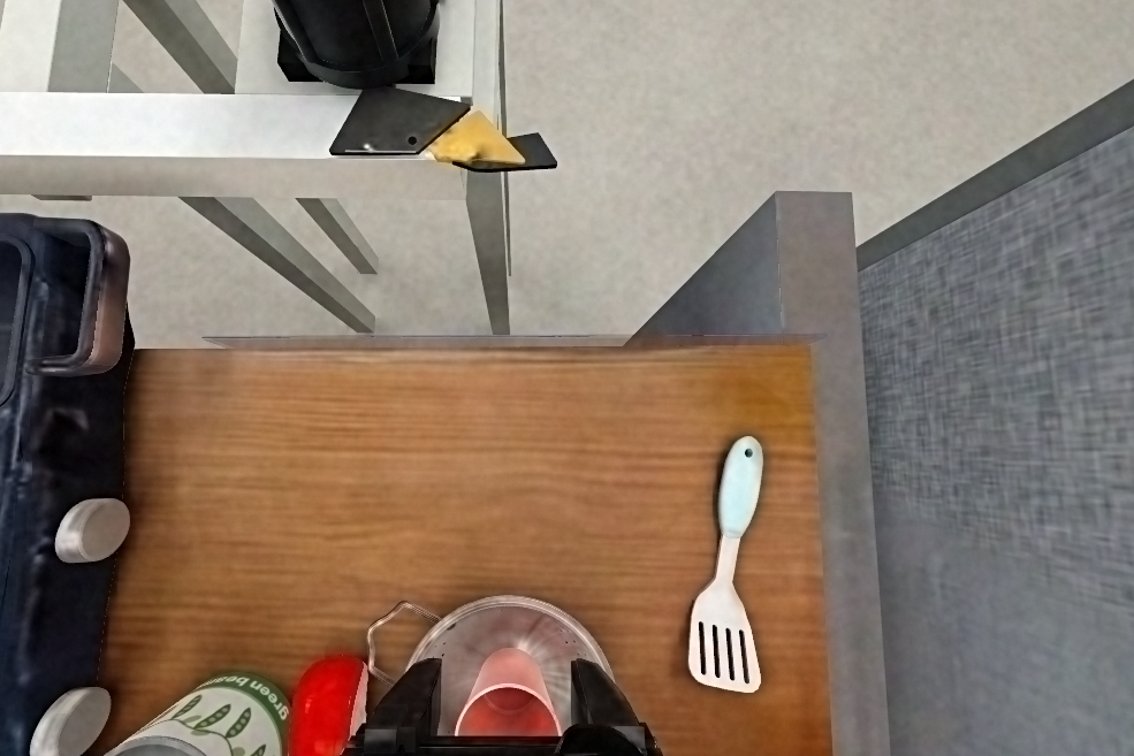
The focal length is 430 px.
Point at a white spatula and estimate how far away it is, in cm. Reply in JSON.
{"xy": [730, 608], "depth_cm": 22.6}
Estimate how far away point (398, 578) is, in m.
0.232
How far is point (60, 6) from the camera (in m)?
0.307
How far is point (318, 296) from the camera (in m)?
0.756
